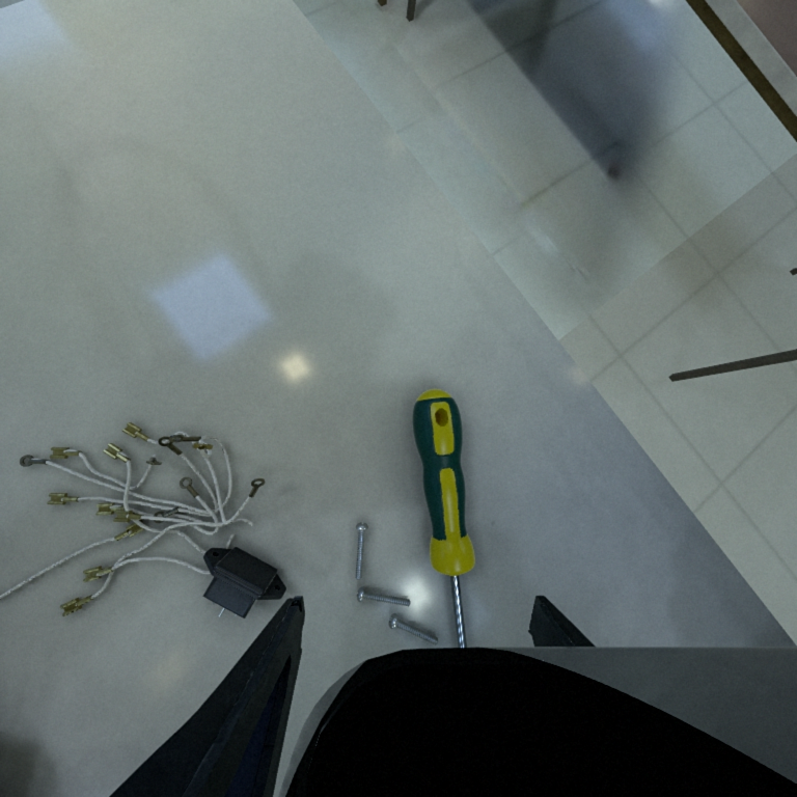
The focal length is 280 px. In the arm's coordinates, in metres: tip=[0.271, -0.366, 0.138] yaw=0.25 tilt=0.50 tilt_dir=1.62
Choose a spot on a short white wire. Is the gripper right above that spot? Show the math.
Short white wire: at (256, 486)
Where the gripper would land: (393, 528)
Offset right in the picture ≈ -0.077 m
Offset up in the picture ≈ 0.033 m
Picture right, in the arm's axes = (cos(yaw), sin(yaw)) = (cos(0.25), sin(0.25)) = (0.969, 0.247)
Picture up, in the arm's axes = (-sin(yaw), cos(yaw)) = (-0.247, 0.969)
Move = offset right * picture right + offset up * picture up = -0.077 * (0.969, 0.247) + 0.033 * (-0.247, 0.969) = (-0.083, 0.013) m
Target = tip + move = (0.271, -0.366) + (-0.083, 0.013) = (0.188, -0.353) m
Distance to move = sqrt((-0.083)^2 + 0.013^2) = 0.084 m
Lined up (within 0.02 m)? 0.084 >= 0.02, so no
